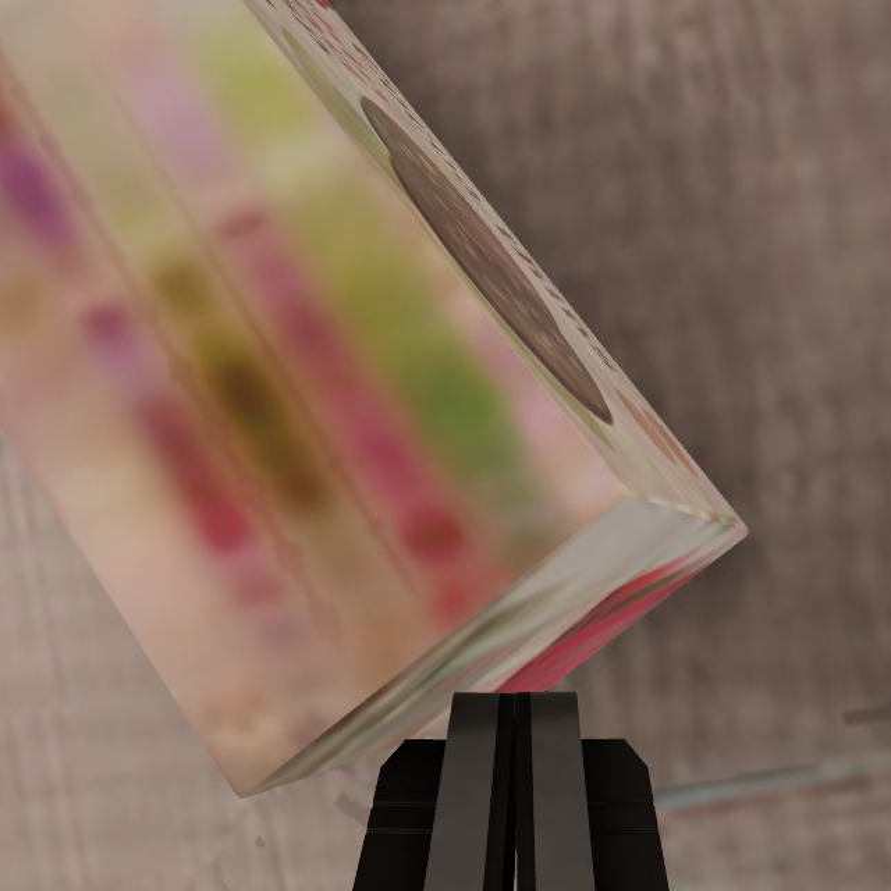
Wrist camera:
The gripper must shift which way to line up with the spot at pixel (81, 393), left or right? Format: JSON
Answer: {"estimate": "left"}
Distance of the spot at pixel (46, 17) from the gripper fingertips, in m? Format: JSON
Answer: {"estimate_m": 0.101}
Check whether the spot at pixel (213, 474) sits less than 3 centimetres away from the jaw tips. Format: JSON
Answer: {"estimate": false}
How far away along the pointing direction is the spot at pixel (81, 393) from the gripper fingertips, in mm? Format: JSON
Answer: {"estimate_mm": 14}
